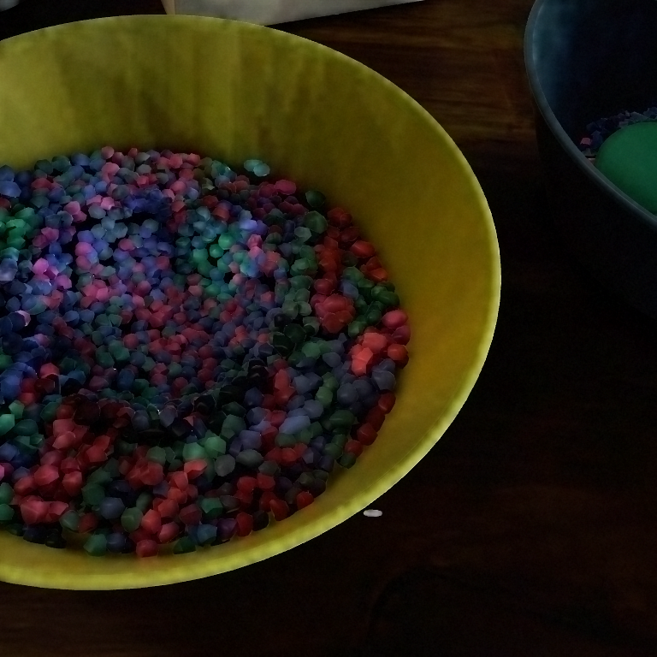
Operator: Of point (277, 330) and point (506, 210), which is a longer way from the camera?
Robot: My answer is point (506, 210).
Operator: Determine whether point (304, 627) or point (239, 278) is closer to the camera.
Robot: That would be point (304, 627).
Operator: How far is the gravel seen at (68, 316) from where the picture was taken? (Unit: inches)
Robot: 8.6 in.
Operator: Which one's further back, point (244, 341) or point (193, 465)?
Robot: It would be point (244, 341).
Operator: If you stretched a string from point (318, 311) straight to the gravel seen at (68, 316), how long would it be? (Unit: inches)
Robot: About 2.8 in apart.
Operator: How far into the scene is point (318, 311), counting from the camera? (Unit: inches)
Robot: 8.6 in from the camera.
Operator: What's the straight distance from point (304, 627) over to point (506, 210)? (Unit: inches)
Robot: Looks like 6.8 in.
